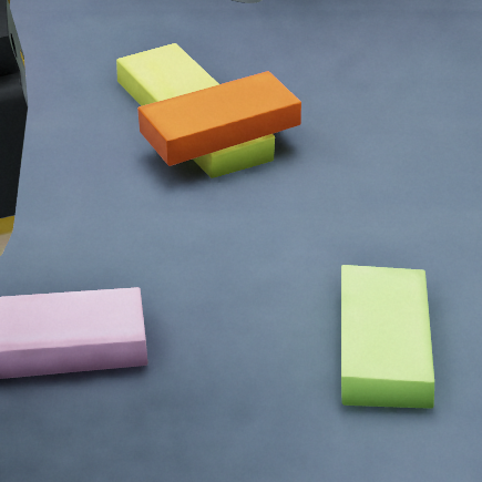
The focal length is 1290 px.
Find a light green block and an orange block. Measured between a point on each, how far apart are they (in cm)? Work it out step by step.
Light green block: pixel (372, 295), depth ≈ 45.5 cm
Orange block: pixel (224, 127), depth ≈ 52.0 cm
Offset across the image ≈ 9.1 cm
Depth offset = 52.0 - 45.5 = 6.5 cm
Distance = √(offset across the image² + depth offset²) = √(9.1² + 6.5²) = 11.2 cm
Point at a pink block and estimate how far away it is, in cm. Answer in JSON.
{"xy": [114, 329], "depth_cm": 43.3}
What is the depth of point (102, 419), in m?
0.418
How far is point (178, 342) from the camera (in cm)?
44.9
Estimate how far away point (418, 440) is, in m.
0.417
